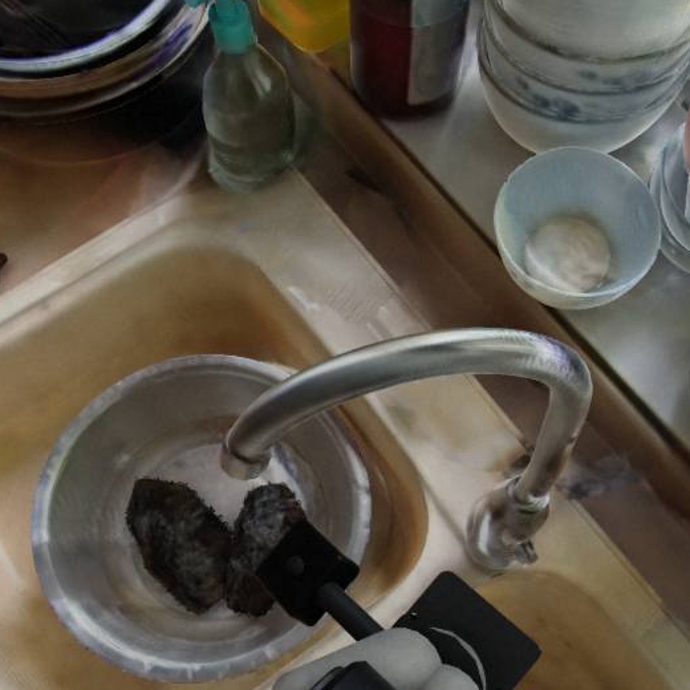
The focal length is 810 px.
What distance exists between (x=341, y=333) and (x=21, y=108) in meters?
0.29

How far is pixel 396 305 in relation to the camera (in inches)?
25.31

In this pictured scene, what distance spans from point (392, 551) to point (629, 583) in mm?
213

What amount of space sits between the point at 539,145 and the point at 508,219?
0.06 meters

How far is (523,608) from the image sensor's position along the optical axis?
637 millimetres

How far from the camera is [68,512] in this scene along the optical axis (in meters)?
0.65

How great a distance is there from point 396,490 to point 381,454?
0.04m

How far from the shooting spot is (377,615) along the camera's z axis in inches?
21.04

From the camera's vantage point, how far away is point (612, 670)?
1.886 ft

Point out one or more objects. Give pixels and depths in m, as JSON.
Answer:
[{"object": "steel tap spout", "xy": [353, 366], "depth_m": 0.313}]

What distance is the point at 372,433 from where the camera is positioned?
63.2 cm

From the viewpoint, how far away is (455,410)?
0.60 metres

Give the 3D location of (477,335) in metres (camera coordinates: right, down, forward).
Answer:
(0.052, -0.003, 0.317)

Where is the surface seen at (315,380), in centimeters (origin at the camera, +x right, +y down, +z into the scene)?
(-1.1, 1.5, 31.8)

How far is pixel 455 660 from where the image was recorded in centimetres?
34.7
